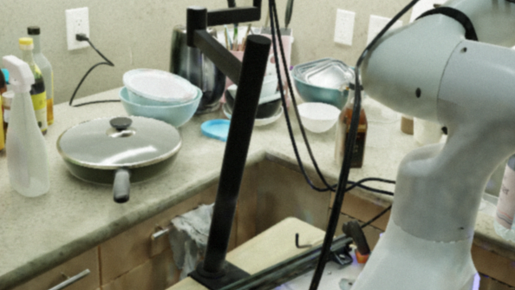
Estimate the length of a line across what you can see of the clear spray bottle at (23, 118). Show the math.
Physical span ≈ 28.5 cm
Opposite edges: (17, 57), (31, 196)
Span in pixels = √((31 − 17)² + (196 − 57)²) = 140 px
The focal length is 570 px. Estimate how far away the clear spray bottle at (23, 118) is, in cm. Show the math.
Distance = focal length × physical span / span in pixels = 570 × 28.5 / 140 = 116.0 cm
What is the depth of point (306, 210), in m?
1.478
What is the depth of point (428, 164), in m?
0.698
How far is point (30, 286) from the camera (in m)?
1.035
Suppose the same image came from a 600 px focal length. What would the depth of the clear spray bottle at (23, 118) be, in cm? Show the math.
Distance = focal length × physical span / span in pixels = 600 × 28.5 / 140 = 122.1 cm
